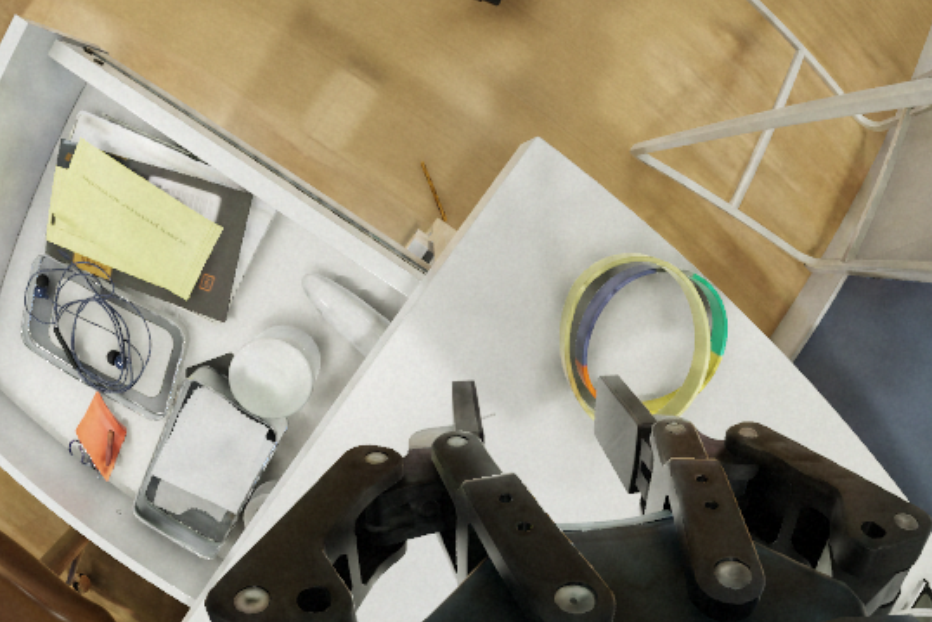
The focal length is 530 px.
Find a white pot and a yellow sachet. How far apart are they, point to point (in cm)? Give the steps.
White pot: pixel (291, 359), depth ≈ 31.7 cm
Yellow sachet: pixel (71, 236), depth ≈ 32.3 cm
Gap across the image ≈ 19.5 cm
Depth gap = 32.3 − 31.7 = 0.6 cm
Distance = √(gap across the image² + depth gap²) = √(19.5² + 0.6²) = 19.5 cm
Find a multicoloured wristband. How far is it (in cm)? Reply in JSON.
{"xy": [615, 286], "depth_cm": 19.5}
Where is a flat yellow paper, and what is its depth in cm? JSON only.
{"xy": [110, 189], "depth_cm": 31.0}
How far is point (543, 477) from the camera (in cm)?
22.6
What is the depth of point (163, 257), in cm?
32.6
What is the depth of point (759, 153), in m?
0.896
